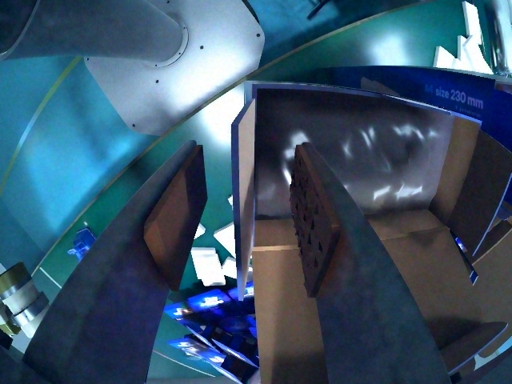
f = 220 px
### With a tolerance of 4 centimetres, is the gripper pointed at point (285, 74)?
no

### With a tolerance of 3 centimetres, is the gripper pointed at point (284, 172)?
yes

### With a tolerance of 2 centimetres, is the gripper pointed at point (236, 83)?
no

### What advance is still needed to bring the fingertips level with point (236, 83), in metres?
0.354 metres

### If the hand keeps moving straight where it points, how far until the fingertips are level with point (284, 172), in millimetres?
7 millimetres

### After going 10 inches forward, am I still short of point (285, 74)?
yes

